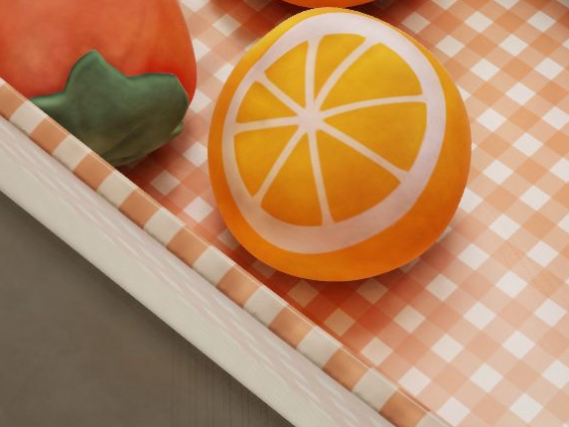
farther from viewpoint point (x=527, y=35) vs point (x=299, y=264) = Point (x=527, y=35)
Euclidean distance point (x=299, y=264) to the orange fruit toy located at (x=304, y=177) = 2 cm
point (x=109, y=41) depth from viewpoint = 33 cm
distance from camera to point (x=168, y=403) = 34 cm
